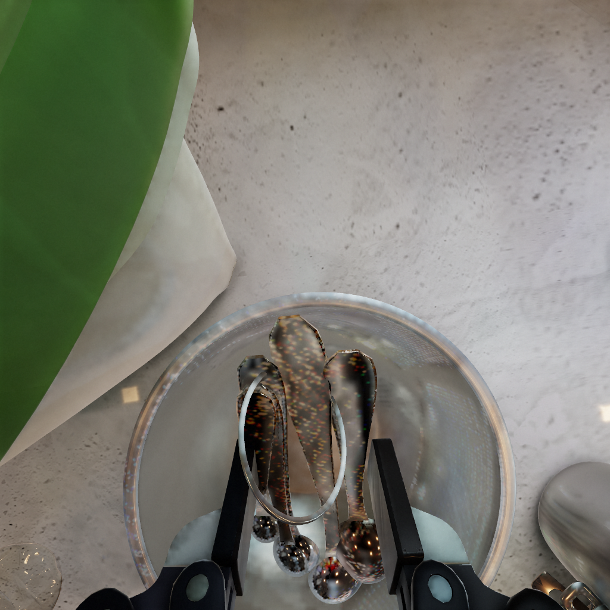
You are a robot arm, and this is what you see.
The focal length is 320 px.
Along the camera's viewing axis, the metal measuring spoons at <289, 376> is 0.096 m out.
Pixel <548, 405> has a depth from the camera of 0.238 m.
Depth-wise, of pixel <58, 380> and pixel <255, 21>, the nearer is pixel <58, 380>.
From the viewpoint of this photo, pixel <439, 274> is 0.239 m away.
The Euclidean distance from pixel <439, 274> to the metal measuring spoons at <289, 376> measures 0.183 m.
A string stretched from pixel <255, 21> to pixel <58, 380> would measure 0.286 m.
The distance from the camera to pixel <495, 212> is 0.240 m.
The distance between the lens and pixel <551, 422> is 0.237 m.
